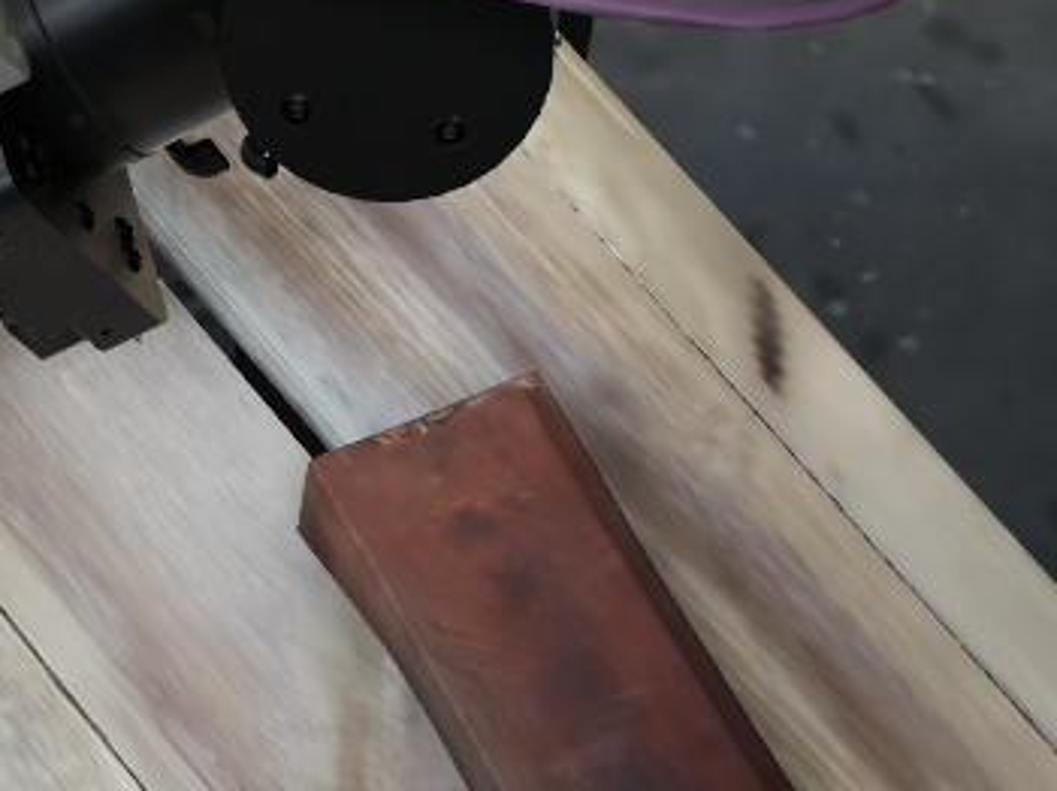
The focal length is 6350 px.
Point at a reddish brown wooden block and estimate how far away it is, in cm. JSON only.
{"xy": [454, 563], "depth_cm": 117.6}
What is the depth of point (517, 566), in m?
1.177
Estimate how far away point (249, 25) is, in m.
1.068
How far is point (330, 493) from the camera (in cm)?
118.1
